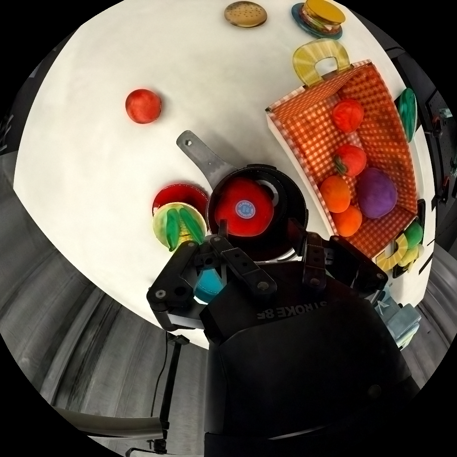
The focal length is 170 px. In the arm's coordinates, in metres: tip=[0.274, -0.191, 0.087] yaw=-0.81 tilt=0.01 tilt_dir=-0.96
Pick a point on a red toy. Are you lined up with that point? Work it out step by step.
Red toy: at (254, 206)
Going straight down, the gripper lands at: (253, 215)
Offset right in the image ≈ 0.000 m
Offset up in the image ≈ 0.009 m
Image right, in the arm's axes = (cos(yaw), sin(yaw)) = (cos(-0.81), sin(-0.81)) = (0.689, -0.724)
Image up, in the arm's axes = (-sin(yaw), cos(yaw)) = (0.724, 0.689)
Move = offset right × image right + offset up × image up = 0.000 × (0.689, -0.724) + 0.009 × (0.724, 0.689) = (0.007, 0.006) m
Target = tip + move = (0.274, -0.191) + (0.007, 0.006) = (0.281, -0.185) m
Distance to move = √(0.007² + 0.006²) = 0.009 m
Lined up (within 0.02 m)? 0.009 < 0.02, so yes
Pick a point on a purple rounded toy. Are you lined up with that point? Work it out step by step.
Purple rounded toy: at (383, 197)
Going straight down, the gripper lands at: (253, 215)
Offset right in the image ≈ 0.207 m
Offset up in the image ≈ 0.028 m
Image right, in the arm's axes = (cos(yaw), sin(yaw)) = (cos(-0.81), sin(-0.81)) = (0.689, -0.724)
Image up, in the arm's axes = (-sin(yaw), cos(yaw)) = (0.724, 0.689)
Move = offset right × image right + offset up × image up = 0.207 × (0.689, -0.724) + 0.028 × (0.724, 0.689) = (0.163, -0.131) m
Target = tip + move = (0.274, -0.191) + (0.163, -0.131) = (0.437, -0.322) m
Distance to move = √(0.163² + (-0.131)²) = 0.209 m
Lined up (within 0.02 m)? 0.209 ≥ 0.02, so no
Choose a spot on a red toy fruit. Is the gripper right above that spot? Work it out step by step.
Red toy fruit: at (350, 119)
Going straight down, the gripper lands at: (253, 215)
Offset right in the image ≈ 0.139 m
Offset up in the image ≈ 0.131 m
Image right, in the arm's axes = (cos(yaw), sin(yaw)) = (cos(-0.81), sin(-0.81)) = (0.689, -0.724)
Image up, in the arm's axes = (-sin(yaw), cos(yaw)) = (0.724, 0.689)
Move = offset right × image right + offset up × image up = 0.139 × (0.689, -0.724) + 0.131 × (0.724, 0.689) = (0.191, -0.010) m
Target = tip + move = (0.274, -0.191) + (0.191, -0.010) = (0.465, -0.201) m
Distance to move = √(0.191² + (-0.010)²) = 0.191 m
Lined up (within 0.02 m)? 0.191 ≥ 0.02, so no
